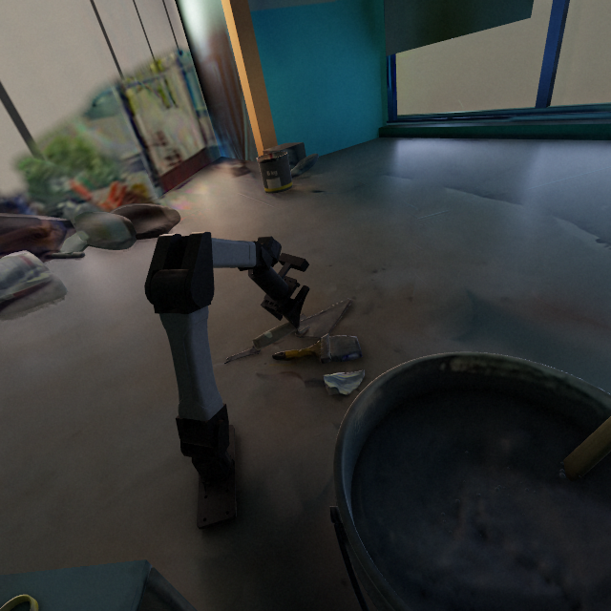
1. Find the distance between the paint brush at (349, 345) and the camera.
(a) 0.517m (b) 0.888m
b
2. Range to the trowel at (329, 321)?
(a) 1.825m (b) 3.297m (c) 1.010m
c
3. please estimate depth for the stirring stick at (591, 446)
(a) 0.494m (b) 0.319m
b
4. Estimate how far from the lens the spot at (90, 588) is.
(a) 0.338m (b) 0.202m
a
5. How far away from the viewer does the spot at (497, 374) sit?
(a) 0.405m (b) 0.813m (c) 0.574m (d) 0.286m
a
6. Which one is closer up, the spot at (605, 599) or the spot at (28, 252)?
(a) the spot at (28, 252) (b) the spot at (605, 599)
b
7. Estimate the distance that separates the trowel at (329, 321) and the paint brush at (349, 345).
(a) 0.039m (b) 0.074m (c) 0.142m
c
